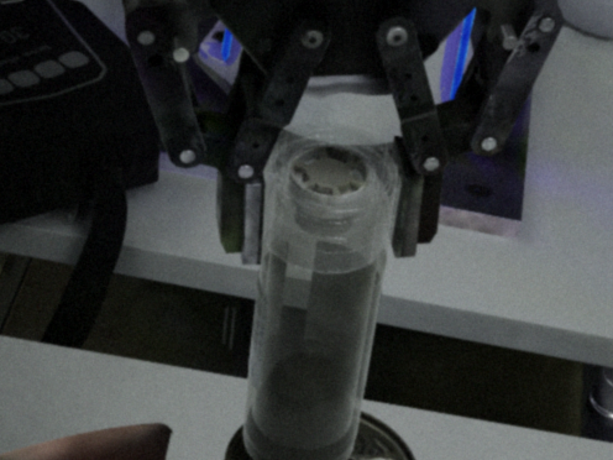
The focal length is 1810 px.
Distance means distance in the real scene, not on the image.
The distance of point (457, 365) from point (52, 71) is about 51.7 centimetres.
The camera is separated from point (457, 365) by 147.4 centimetres.
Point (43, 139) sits 104.5 centimetres from the camera.
